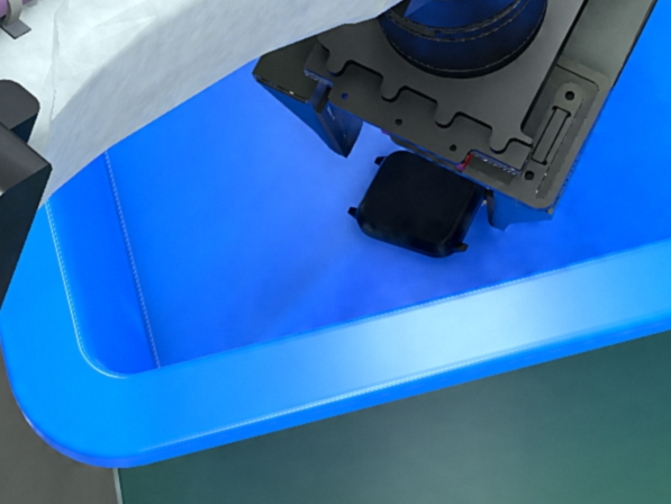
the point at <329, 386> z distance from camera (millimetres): 849
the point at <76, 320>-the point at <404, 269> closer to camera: point at <76, 320>
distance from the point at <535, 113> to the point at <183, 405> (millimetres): 152
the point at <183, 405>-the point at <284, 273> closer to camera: point at <183, 405>
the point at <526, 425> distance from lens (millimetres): 973
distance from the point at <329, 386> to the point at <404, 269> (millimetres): 149
